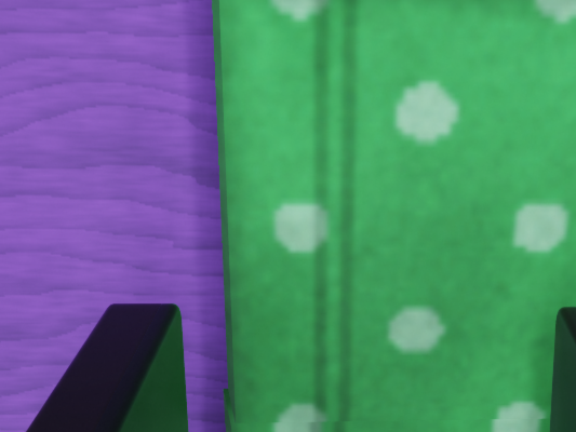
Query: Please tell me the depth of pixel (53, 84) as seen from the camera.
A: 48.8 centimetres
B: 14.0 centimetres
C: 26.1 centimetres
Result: B
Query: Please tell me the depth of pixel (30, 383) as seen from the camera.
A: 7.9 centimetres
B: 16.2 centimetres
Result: B
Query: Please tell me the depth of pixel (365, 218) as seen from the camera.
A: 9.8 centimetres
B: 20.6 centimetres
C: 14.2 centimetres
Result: C
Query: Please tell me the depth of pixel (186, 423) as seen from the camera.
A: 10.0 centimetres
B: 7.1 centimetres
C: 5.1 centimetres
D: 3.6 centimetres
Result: A
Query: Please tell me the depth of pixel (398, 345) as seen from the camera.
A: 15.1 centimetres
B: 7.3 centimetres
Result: A
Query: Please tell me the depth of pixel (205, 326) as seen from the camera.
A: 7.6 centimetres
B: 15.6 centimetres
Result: B
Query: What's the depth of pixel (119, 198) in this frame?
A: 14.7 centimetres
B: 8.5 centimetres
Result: A
